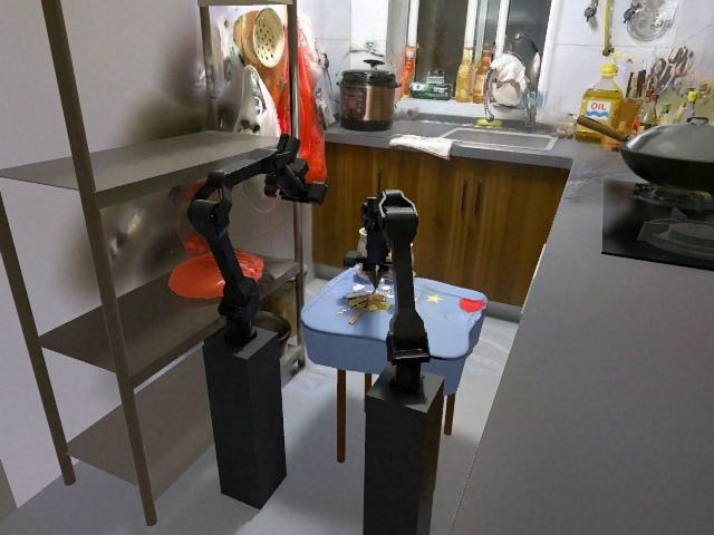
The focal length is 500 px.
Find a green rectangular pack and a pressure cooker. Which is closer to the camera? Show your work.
Green rectangular pack: pixel (426, 89), depth ≈ 281.3 cm
Pressure cooker: pixel (368, 109), depth ≈ 243.5 cm
Compare the depths: 243.5 < 281.3
Closer: pressure cooker
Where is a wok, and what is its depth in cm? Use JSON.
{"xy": [673, 174], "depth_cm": 132.5}
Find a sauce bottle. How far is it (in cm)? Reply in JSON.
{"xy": [652, 112], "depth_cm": 204.4}
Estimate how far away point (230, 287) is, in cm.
124.9
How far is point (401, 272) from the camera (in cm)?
111.8
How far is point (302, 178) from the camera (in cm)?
141.3
